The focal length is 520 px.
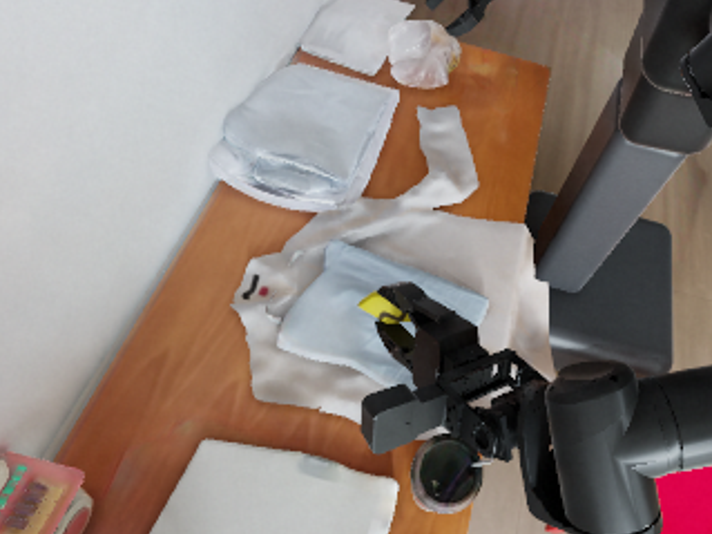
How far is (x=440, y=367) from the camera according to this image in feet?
1.788

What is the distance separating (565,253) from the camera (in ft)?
3.746

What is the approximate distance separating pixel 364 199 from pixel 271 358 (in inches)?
13.35

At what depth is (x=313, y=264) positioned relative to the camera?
3.266ft

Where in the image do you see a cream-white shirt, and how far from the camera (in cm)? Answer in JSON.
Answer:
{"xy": [398, 222], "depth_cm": 101.2}

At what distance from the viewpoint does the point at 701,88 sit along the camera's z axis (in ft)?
1.604

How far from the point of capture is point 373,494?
0.807 m

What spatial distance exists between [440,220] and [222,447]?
1.750ft

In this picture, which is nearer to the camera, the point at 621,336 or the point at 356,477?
the point at 356,477

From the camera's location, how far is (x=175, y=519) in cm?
81.2

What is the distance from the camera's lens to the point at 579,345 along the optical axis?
1231 millimetres

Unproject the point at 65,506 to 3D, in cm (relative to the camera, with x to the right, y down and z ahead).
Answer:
(-33.8, 28.7, 76.4)

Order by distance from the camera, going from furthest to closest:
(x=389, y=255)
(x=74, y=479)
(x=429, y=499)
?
(x=389, y=255) > (x=74, y=479) > (x=429, y=499)

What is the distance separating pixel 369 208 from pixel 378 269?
132 mm

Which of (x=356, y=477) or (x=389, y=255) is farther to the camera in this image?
(x=389, y=255)

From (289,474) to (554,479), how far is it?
1.533 feet

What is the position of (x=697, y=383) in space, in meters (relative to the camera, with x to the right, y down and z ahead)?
(0.269, 0.093, 0.374)

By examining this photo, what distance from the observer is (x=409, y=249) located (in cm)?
100.4
